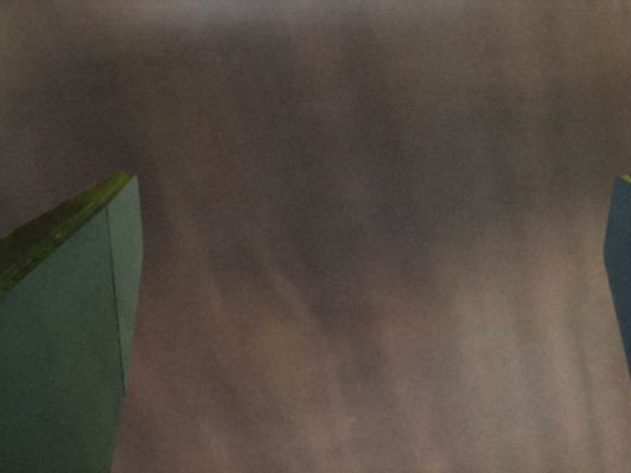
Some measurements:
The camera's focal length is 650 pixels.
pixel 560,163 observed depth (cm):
25.4
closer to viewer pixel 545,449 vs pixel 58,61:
pixel 58,61
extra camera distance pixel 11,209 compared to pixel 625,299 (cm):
17.2
